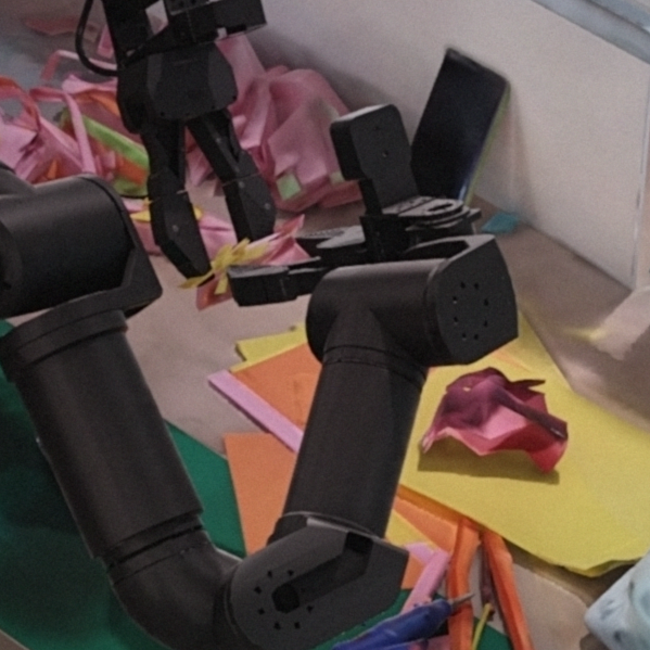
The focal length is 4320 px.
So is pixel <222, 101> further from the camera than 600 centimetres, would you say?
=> no
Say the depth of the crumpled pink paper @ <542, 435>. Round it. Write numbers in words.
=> three hundred fifty-three centimetres
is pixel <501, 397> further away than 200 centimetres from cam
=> yes
